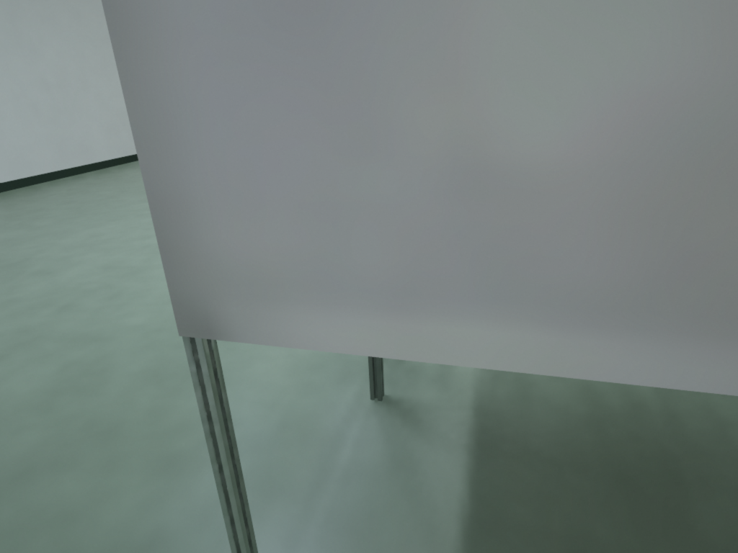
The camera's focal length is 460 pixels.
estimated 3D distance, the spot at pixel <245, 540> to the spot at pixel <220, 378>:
30 cm.
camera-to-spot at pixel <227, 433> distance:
68 cm.
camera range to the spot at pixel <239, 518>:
72 cm.
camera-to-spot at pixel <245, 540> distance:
74 cm.
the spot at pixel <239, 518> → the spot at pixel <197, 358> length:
29 cm.
